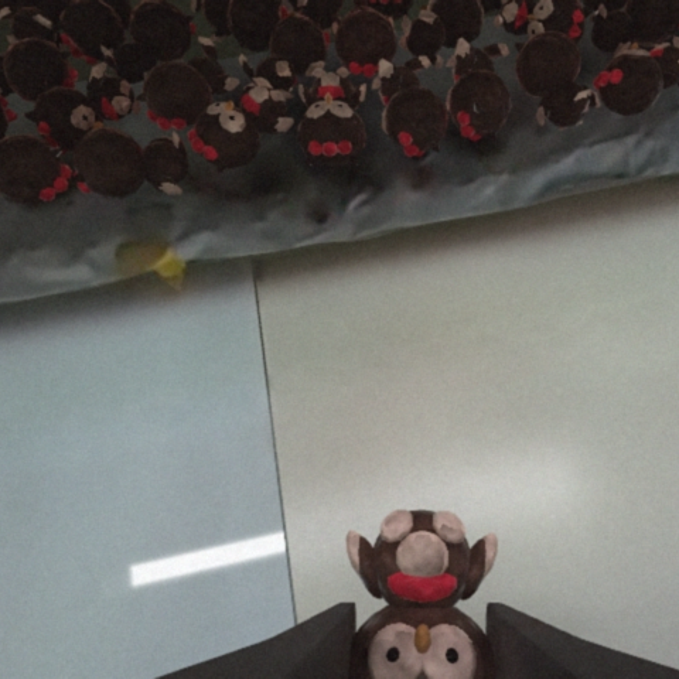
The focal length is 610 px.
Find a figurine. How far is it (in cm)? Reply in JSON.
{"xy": [410, 129], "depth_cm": 21.1}
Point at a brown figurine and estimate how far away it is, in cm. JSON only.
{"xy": [423, 599], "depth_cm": 9.3}
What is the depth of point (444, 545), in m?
0.096
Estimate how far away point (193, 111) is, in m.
0.215
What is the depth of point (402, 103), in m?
0.209
